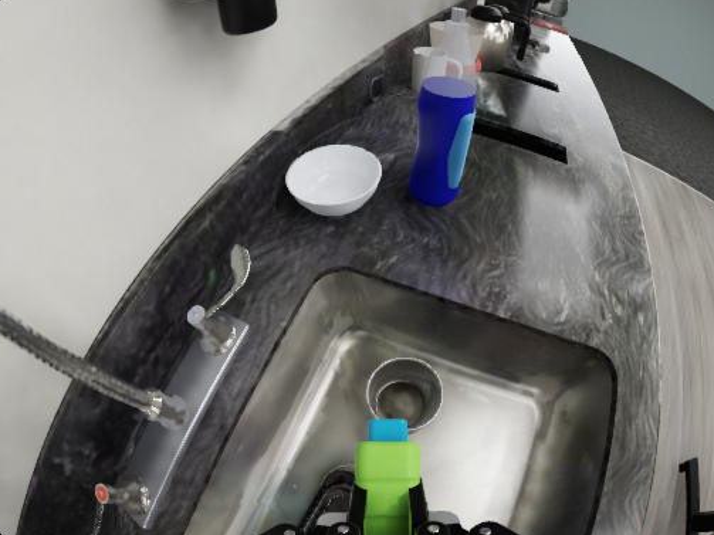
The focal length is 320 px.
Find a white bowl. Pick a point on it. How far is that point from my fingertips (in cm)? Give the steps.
Where the fingertips would meet: pixel (387, 493), depth ≈ 13.2 cm
White bowl: pixel (331, 185), depth ≈ 46.8 cm
Ahead = object depth − fingertip depth = 46.8 − 13.2 = 33.6 cm
Right of the fingertips ≈ -8.2 cm
Down from the fingertips ≈ -23.3 cm
Straight-line distance = √(ahead² + right² + down²) = √(33.6² + (-8.2)² + (-23.3)²) = 41.7 cm
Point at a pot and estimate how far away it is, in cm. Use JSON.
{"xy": [487, 53], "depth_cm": 73.1}
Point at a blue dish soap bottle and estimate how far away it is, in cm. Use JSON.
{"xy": [430, 175], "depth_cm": 40.9}
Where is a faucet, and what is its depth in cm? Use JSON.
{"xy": [138, 500], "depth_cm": 19.3}
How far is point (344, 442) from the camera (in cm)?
40.0
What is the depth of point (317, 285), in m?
0.39
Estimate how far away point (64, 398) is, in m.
0.17
